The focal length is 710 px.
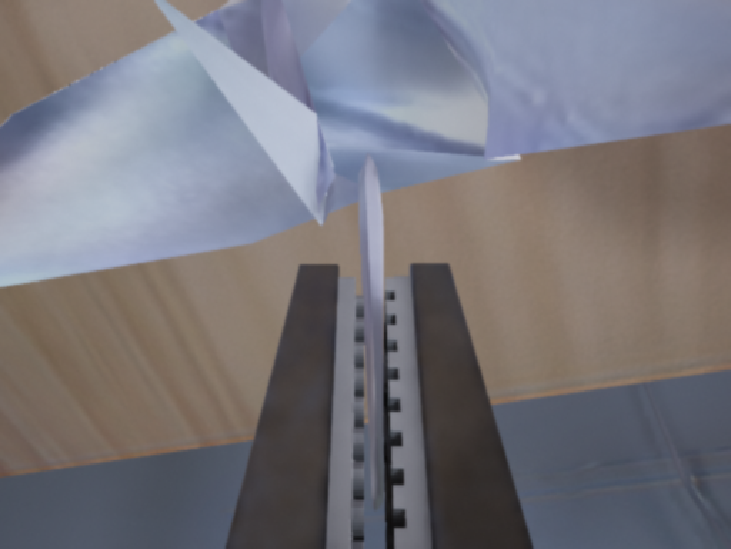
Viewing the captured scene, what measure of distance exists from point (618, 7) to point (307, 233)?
24.4 cm

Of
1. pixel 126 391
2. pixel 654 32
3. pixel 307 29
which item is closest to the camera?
pixel 654 32

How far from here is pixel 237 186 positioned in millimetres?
135

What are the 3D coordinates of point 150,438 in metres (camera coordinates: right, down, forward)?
(-0.127, 0.097, 0.421)

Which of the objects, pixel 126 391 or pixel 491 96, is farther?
pixel 126 391

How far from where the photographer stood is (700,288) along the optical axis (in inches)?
13.17

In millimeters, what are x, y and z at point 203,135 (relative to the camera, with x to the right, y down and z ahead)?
(-29, -25, 126)

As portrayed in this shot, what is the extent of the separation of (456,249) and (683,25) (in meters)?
0.242

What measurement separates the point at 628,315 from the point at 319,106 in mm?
275

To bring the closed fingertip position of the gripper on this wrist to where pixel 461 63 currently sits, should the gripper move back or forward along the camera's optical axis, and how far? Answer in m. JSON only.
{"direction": "forward", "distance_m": 0.034}

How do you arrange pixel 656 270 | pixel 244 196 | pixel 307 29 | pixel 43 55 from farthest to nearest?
1. pixel 656 270
2. pixel 43 55
3. pixel 244 196
4. pixel 307 29

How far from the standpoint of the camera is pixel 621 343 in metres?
0.359

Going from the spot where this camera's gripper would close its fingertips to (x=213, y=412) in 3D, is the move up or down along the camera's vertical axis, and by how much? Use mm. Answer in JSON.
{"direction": "down", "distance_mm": 68}

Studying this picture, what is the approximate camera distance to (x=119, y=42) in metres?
0.273

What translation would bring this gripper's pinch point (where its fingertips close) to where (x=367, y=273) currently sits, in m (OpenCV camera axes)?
(-0.001, -0.010, 0.006)

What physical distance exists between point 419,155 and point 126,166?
52 mm

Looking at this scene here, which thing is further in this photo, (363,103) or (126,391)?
(126,391)

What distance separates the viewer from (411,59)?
0.393 ft

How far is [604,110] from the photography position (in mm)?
95

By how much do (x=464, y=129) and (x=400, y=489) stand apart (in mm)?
85

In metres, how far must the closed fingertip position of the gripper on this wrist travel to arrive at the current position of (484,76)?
0.049

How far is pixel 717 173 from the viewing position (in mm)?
297

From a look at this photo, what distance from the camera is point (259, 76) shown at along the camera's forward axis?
0.072 metres

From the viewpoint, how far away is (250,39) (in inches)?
4.41

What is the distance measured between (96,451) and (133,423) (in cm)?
3.9

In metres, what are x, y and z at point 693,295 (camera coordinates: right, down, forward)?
(0.155, 0.010, 0.337)

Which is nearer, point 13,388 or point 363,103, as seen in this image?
point 363,103
